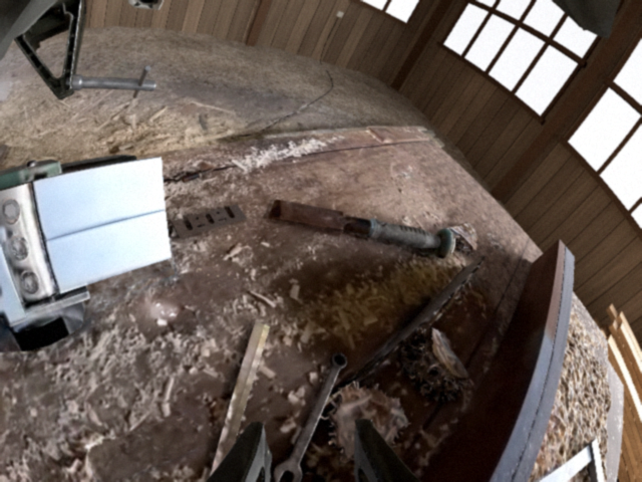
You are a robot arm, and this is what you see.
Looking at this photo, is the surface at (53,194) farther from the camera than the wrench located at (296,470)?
no
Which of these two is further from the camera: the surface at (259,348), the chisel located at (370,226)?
the chisel located at (370,226)
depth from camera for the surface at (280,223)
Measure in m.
0.362 meters
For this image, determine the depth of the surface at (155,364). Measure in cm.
20.6 centimeters
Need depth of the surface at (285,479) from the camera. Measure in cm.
18.6 centimeters
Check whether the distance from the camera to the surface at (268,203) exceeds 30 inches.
no
